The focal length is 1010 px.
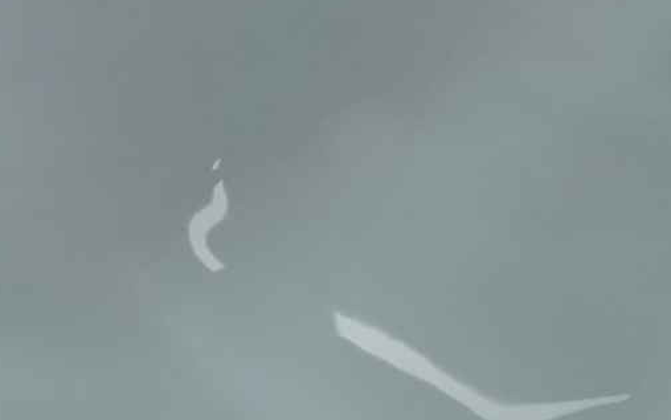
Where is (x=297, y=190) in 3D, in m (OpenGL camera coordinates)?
(-0.036, 0.018, -0.938)

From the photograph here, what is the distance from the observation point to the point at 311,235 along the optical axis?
90.2 centimetres

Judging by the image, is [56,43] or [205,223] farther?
[205,223]

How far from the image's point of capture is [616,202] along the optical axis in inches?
34.27

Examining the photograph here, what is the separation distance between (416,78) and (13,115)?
388 mm

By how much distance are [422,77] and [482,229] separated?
186 millimetres

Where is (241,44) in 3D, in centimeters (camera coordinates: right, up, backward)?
(-8.9, 15.7, -95.4)

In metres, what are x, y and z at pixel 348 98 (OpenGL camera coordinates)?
(0.013, 0.109, -0.990)

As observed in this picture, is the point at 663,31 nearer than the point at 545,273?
No

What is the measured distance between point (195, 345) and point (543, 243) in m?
0.31

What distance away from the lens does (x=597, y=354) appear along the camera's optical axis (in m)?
0.79

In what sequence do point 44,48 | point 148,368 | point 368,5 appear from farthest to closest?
1. point 368,5
2. point 44,48
3. point 148,368

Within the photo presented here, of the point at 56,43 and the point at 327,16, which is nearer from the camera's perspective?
the point at 56,43

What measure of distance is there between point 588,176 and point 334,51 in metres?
0.29

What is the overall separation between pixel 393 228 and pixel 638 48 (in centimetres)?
29.5

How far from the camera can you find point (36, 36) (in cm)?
79.9

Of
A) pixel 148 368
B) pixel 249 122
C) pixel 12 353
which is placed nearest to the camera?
pixel 12 353

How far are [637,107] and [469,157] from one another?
0.520ft

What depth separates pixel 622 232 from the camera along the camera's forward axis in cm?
85.3

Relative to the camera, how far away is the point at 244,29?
0.95 metres

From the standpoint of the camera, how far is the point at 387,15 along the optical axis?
1.04m

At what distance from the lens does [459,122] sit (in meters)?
0.95

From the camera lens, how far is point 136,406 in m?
0.71
